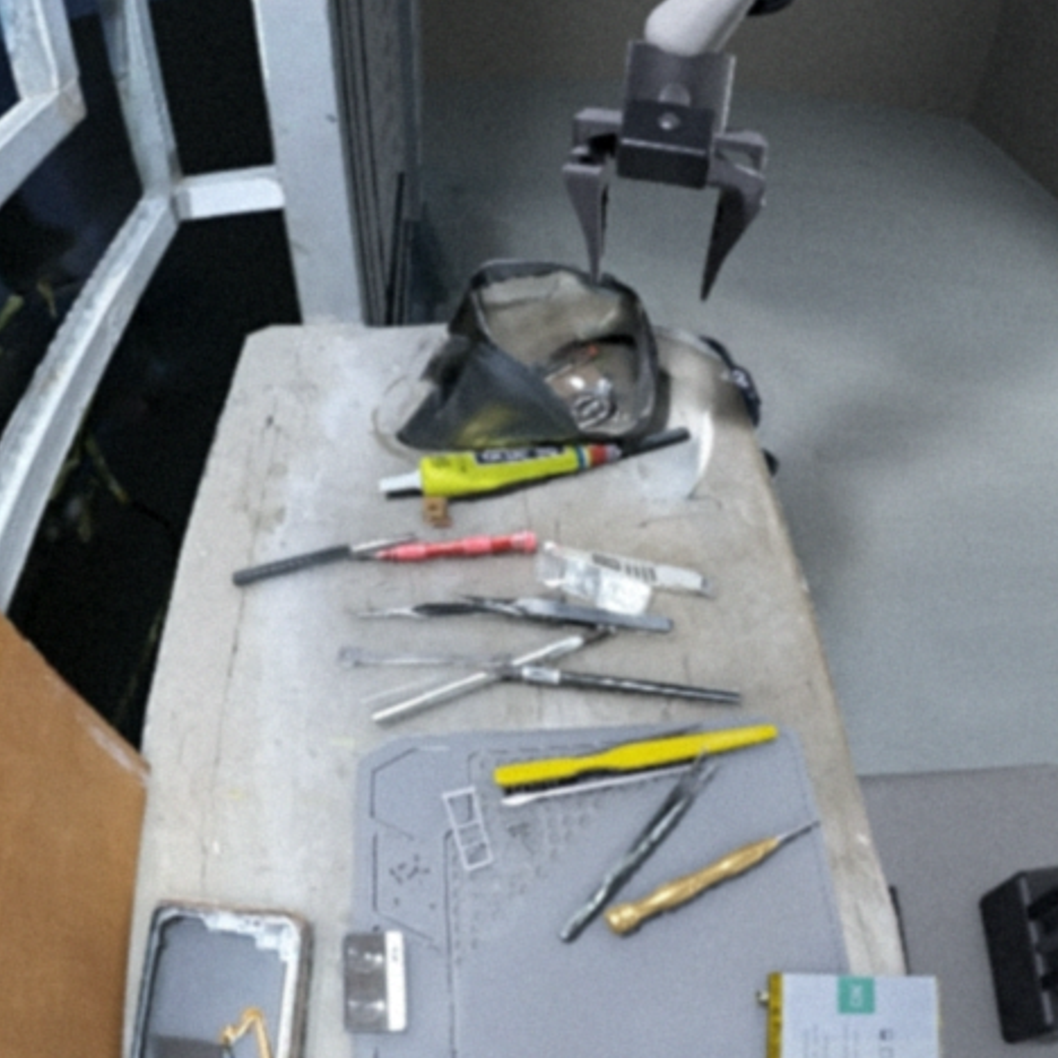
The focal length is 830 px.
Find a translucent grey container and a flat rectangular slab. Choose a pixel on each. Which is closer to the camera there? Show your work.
Translucent grey container: at (521, 299), depth ≈ 56.4 cm
Flat rectangular slab: at (828, 1011), depth ≈ 33.8 cm
Comparison: 33.8 < 56.4
Closer to the camera: flat rectangular slab
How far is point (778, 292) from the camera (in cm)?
168.4
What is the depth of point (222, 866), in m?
0.378
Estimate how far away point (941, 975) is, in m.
0.693
